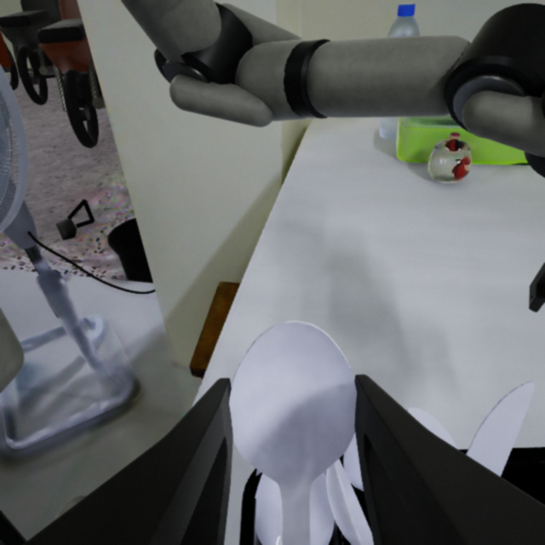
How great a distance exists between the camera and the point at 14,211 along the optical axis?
2.321 feet

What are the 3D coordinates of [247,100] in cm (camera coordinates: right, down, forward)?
(-2.3, -15.9, 40.3)

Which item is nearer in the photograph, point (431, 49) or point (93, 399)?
point (431, 49)

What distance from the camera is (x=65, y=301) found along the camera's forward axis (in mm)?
1046

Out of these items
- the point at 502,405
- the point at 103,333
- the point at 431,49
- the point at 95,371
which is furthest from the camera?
the point at 103,333

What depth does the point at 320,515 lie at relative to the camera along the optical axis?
18.3 cm

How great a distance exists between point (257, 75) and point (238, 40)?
49 mm

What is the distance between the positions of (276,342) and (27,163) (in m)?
0.706

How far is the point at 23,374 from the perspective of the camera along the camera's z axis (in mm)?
1375

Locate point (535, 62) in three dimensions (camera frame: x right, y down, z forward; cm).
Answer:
(15.0, -12.0, 24.8)

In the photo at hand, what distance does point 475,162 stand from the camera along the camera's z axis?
2.544ft

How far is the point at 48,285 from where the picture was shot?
39.47 inches

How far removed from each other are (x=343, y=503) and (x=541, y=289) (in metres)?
0.154

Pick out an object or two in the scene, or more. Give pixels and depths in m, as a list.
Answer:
- white knife (504,427): 0.184 m
- standing fan (79,386): 1.320 m

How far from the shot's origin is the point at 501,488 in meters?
0.061

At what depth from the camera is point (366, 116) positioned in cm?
35.4

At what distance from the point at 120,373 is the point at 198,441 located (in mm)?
1383

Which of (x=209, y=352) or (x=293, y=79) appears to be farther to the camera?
(x=209, y=352)
